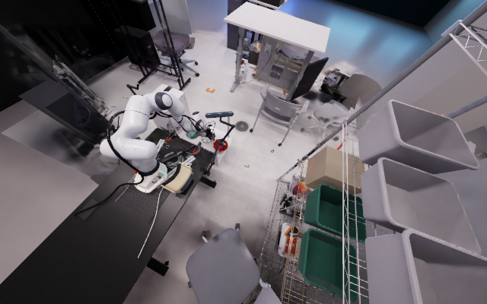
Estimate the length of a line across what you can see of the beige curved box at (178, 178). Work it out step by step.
Actual span: about 12.5 cm
Edges: (173, 174), (188, 185)
Span in pixels = sqrt((188 - 173)^2 + (185 - 174)^2) = 19 px
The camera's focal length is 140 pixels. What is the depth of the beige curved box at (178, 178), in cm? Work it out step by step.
Distance from the camera = focal length * actual span / span in pixels = 140 * 12.5 / 19 = 92.1 cm
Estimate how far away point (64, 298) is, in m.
0.726
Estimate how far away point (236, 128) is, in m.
2.294
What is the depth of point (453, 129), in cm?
62.0
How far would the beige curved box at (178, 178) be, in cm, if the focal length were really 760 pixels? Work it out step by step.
Distance from the camera = focal length * actual span / span in pixels = 760 * 12.5 / 19 = 500.0 cm
